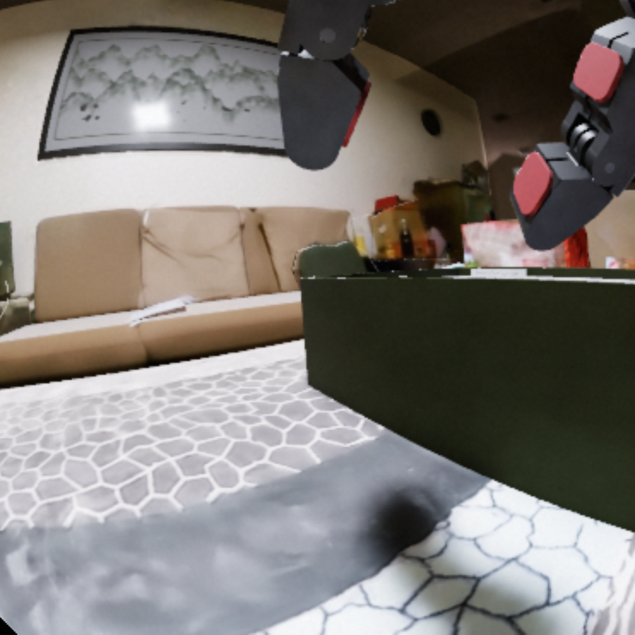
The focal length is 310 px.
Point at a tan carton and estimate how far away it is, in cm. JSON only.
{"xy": [409, 238], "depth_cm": 201.0}
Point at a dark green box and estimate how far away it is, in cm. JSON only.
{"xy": [445, 358], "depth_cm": 17.9}
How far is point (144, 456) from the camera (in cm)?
19.1
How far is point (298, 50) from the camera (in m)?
0.089
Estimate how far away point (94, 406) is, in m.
0.268
